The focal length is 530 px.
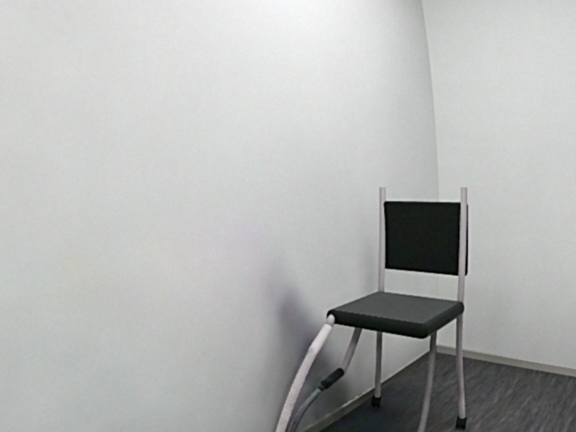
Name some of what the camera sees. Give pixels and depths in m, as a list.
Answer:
- chair (410, 323): 1.939 m

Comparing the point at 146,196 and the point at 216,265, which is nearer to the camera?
the point at 146,196

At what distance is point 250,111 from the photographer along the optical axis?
6.459 feet

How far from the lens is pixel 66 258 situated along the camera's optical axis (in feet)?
4.51

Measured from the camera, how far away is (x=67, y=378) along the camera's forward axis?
1.37 m

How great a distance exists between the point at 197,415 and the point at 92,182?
35.68 inches

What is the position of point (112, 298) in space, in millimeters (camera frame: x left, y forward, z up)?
(516, 1496, -242)

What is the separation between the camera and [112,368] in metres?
1.49

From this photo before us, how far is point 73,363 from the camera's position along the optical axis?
1.39m

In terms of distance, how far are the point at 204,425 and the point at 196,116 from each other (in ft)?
3.59

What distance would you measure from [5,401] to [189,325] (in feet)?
2.23

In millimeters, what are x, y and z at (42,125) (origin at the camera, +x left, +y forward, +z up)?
(651, 1317, 259)

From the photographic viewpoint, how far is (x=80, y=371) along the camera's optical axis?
1.40m

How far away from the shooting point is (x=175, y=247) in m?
1.69

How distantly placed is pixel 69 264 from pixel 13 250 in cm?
17.6

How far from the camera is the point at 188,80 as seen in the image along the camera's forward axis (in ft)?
5.68
